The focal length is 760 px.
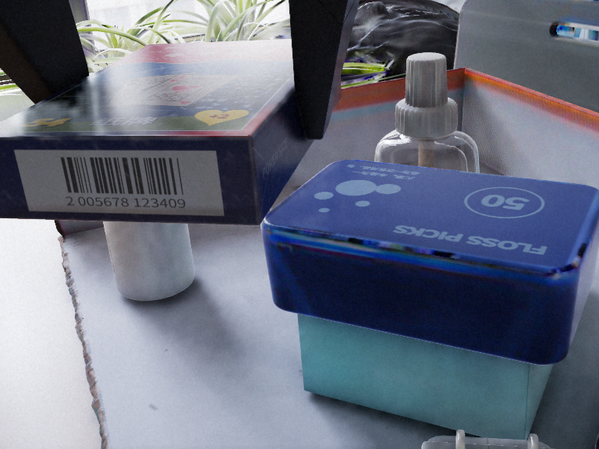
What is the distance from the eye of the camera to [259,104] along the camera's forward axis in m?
0.157

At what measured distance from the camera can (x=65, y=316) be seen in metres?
0.305

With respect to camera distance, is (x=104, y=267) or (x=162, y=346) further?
(x=104, y=267)

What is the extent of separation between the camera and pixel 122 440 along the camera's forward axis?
0.231 m

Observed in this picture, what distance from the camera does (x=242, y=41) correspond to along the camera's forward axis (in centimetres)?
22.1

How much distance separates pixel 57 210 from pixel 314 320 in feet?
0.319

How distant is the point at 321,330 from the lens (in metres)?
0.229

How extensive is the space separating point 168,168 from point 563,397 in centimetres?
15.3

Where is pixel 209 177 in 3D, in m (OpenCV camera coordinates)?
(-0.017, -0.009, 0.144)

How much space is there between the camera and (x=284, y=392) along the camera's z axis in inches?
9.68

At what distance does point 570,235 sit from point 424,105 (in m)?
0.142

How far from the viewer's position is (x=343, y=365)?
0.231 m

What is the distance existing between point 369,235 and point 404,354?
0.124 feet

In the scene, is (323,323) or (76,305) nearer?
(323,323)

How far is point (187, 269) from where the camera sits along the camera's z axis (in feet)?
1.010

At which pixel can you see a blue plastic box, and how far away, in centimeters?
(438, 275), 19.8 centimeters

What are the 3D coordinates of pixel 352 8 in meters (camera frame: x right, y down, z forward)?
(0.012, -0.046, 0.163)

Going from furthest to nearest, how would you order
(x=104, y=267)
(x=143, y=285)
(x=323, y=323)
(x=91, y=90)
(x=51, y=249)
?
(x=51, y=249) → (x=104, y=267) → (x=143, y=285) → (x=323, y=323) → (x=91, y=90)
